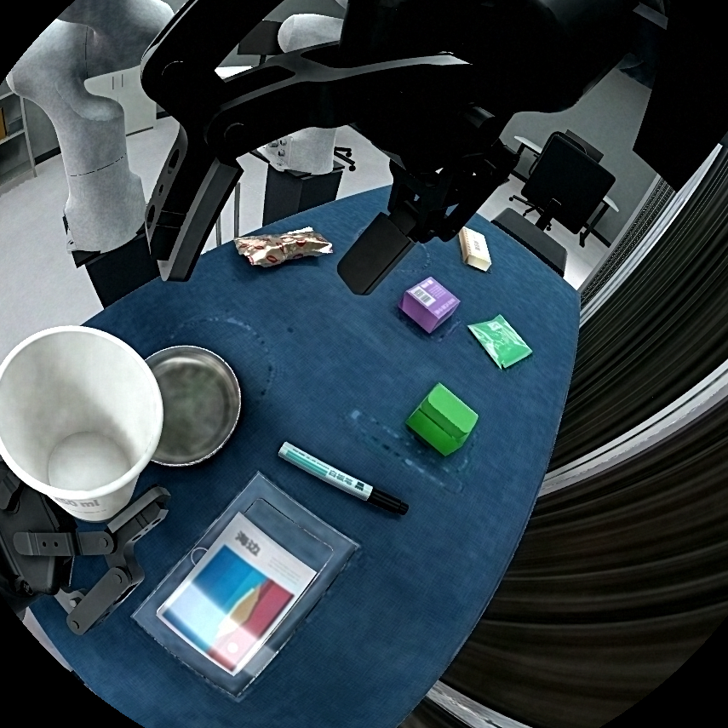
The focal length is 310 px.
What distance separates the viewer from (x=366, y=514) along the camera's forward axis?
290 millimetres

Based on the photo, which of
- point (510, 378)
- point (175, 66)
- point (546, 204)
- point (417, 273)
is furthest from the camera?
point (546, 204)

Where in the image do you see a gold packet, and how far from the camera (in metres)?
(261, 246), 0.402 metres

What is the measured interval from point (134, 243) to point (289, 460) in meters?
0.444

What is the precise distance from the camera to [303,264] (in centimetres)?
45.8

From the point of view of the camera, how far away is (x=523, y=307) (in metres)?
0.563

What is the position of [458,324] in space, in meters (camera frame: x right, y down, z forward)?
(0.151, -0.061, 0.477)

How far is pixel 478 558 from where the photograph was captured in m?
0.286

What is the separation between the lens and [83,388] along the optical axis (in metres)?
0.110

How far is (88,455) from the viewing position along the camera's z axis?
0.120 meters

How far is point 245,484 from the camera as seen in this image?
0.274 metres

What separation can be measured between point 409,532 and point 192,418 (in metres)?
0.251

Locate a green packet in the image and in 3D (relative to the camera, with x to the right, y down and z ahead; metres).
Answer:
(501, 331), at (0.231, -0.052, 0.486)

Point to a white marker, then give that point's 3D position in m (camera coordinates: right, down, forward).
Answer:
(350, 486), at (-0.014, 0.120, 0.287)

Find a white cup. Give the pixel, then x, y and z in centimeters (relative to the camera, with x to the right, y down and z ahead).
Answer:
[88,408], at (-14.6, 2.7, 11.9)

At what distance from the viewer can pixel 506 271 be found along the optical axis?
0.624 m

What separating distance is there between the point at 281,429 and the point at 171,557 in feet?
0.587

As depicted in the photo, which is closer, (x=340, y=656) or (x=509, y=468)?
(x=340, y=656)

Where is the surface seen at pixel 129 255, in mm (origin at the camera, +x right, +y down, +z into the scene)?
(-406, -177, 404)

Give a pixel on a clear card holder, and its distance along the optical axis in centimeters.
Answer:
(237,588), 21.4 centimeters

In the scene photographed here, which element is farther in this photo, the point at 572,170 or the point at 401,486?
the point at 572,170

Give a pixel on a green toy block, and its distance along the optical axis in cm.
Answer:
[458,419], 31.2 cm
